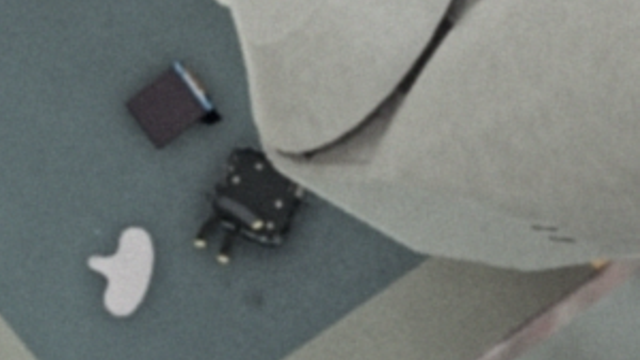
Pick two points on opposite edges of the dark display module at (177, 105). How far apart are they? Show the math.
Physical size ≈ 3.2 cm
Endpoints: (145, 129), (202, 88)
Size in pixels = √((202 − 145)² + (129 − 88)²) = 70 px
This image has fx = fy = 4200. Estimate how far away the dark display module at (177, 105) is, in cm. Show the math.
Depth = focal length × physical size ÷ size in pixels = 4200 × 3.2 ÷ 70 = 192.0 cm
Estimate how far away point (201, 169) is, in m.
1.835
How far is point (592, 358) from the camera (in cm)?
247.3
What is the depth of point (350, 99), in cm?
126.8
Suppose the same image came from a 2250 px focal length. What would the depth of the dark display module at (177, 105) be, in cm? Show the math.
Depth = focal length × physical size ÷ size in pixels = 2250 × 3.2 ÷ 70 = 102.9 cm
